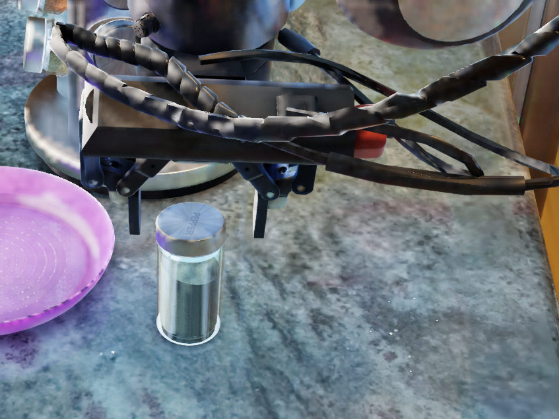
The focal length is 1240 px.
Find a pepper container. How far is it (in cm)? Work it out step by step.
Pixel: (194, 295)
Edge pixels: (156, 293), (222, 294)
Apparent span = √((222 - 156)² + (294 - 293)²) = 66 px
Physical span ≈ 4.3 cm
Distance from the camera = focal length · physical span / apparent span = 1240 · 4.3 / 66 = 80.8 cm
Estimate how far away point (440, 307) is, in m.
0.878
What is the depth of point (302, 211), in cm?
96.2
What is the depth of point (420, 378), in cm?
81.9
